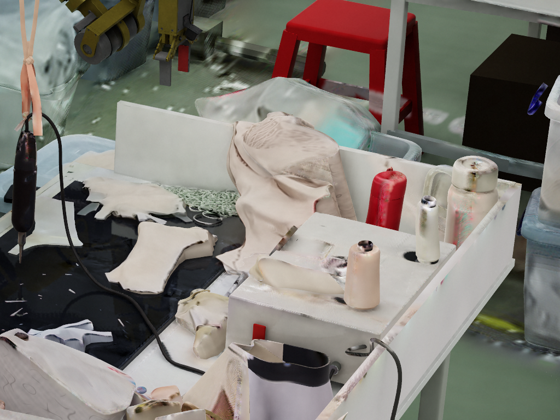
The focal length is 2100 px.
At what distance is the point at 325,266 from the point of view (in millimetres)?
3617

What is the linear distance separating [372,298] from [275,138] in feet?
1.993

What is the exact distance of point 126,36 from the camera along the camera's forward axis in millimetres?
4294

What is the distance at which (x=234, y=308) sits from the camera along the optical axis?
3.492 m

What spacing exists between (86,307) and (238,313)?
309 millimetres

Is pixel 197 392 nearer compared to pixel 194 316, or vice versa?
pixel 197 392

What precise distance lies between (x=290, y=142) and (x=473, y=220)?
0.386 metres

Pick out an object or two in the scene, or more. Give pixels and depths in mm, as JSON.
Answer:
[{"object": "cream fabric scrap", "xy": [287, 277], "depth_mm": 3533}]

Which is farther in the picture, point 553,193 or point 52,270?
point 553,193

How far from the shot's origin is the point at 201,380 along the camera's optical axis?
335.4 centimetres

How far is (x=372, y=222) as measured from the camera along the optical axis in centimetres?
387.2

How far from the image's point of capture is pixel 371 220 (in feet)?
12.704

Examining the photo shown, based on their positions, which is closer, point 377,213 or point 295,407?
point 295,407

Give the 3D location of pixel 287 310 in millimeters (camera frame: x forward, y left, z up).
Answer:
(3456, -13, -165)

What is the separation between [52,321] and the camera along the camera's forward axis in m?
3.589

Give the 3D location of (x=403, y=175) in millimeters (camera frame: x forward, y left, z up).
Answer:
(3857, -227, 63)

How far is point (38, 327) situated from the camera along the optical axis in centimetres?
356.7

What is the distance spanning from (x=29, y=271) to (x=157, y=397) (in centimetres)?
57.6
